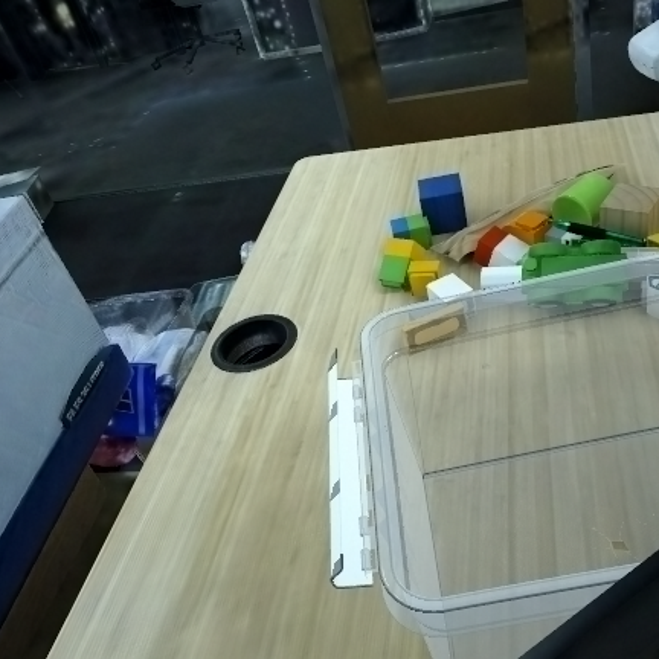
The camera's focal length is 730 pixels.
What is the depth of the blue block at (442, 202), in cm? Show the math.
Actual size ≈ 6.8 cm
Endpoints: (438, 177), (447, 233)
Apparent size = √((447 − 438)² + (233 − 177)²) = 57 px
Depth = focal length × actual size ÷ apparent size = 730 × 6.8 ÷ 57 = 87.1 cm
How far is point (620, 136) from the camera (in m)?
0.976
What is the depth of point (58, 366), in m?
0.939
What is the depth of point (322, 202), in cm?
99.8
